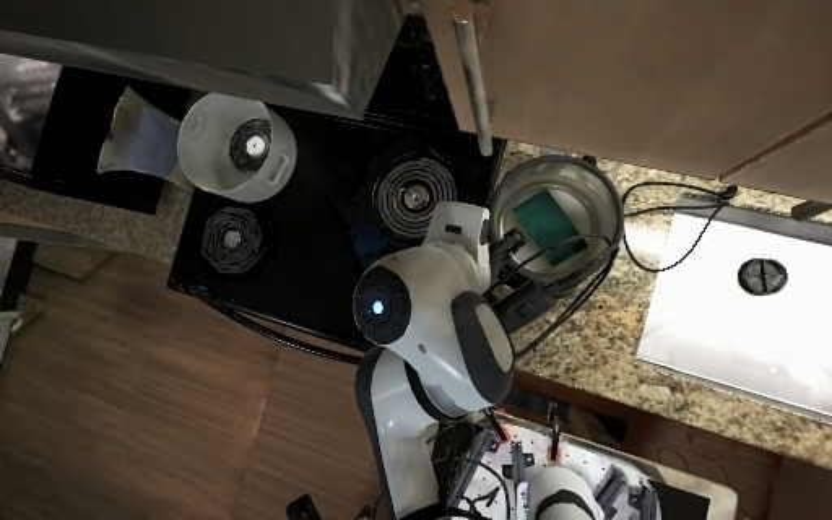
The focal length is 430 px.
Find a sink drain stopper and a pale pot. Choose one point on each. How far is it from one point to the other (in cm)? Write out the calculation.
Sink drain stopper: at (766, 280), depth ≈ 100.5 cm
Pale pot: at (212, 137), depth ≈ 109.0 cm
Offset across the image ≈ 138.9 cm
Depth offset = 109.0 - 100.5 = 8.5 cm
Distance = √(offset across the image² + depth offset²) = √(138.9² + 8.5²) = 139.2 cm
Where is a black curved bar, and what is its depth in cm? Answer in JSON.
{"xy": [265, 330], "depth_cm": 113.8}
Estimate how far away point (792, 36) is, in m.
0.205
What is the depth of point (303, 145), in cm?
108.2
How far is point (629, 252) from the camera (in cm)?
94.8
